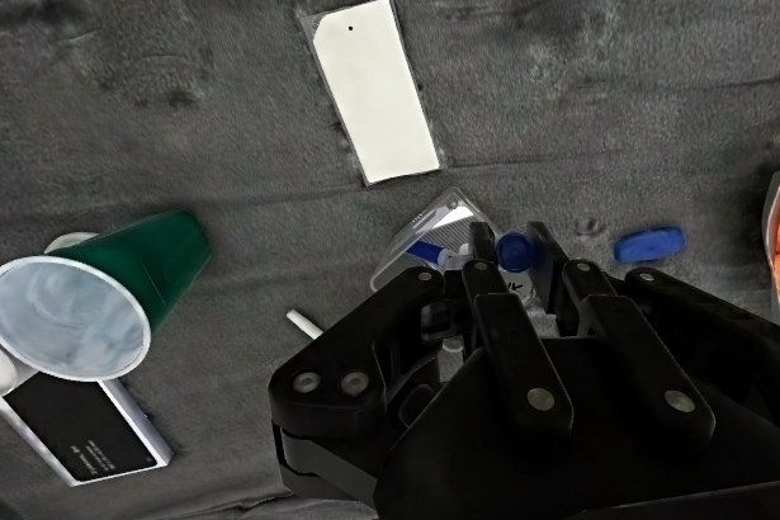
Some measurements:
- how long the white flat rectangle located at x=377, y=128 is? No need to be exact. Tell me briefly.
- close to 0.14 metres
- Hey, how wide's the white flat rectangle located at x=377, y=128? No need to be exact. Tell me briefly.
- roughly 0.07 metres
